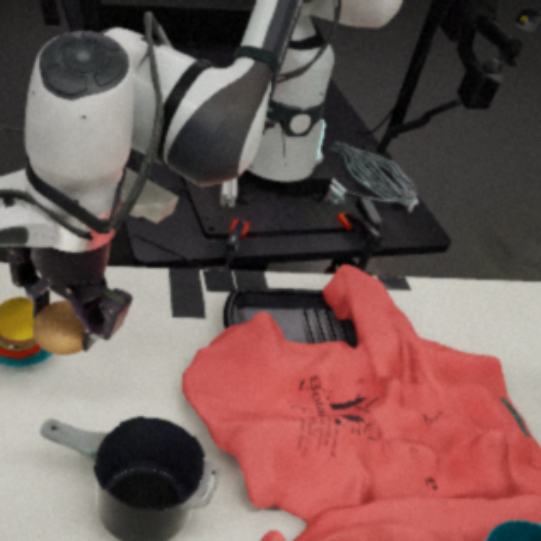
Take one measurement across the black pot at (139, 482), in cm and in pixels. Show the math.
Real size: about 11.4 cm
Edges: (95, 489), (184, 428)
Size in the image = sqrt((184 - 95)^2 + (489 - 428)^2) = 108 px
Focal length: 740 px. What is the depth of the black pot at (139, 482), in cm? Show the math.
Depth = focal length * real size / size in the image = 740 * 11.4 / 108 = 78.1 cm
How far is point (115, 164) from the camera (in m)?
0.61
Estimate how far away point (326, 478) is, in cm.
86.2
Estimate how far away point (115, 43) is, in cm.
57.8
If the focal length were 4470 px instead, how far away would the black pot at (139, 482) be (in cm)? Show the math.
Depth = focal length * real size / size in the image = 4470 * 11.4 / 108 = 471.8 cm
